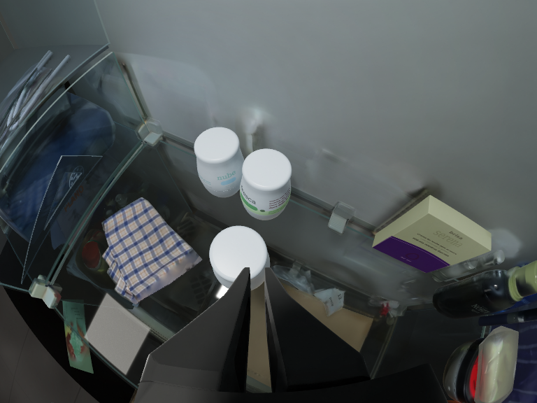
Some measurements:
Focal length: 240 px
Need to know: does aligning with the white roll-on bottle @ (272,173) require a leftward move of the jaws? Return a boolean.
false

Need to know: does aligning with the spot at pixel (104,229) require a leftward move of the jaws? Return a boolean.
true

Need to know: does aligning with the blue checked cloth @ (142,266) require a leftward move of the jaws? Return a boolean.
true

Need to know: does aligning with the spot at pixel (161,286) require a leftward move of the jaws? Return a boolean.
true

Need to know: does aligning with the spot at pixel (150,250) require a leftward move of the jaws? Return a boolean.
true

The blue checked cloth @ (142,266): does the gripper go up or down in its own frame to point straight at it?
down

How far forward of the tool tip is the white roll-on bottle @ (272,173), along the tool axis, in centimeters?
about 11.0cm

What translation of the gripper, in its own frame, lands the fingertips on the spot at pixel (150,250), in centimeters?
left 12.7cm, down 6.9cm, forward 11.4cm

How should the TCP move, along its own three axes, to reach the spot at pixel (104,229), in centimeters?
left 19.7cm, down 4.9cm, forward 12.5cm

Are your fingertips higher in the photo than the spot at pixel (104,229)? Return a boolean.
false

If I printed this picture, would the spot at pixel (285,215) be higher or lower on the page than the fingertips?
higher

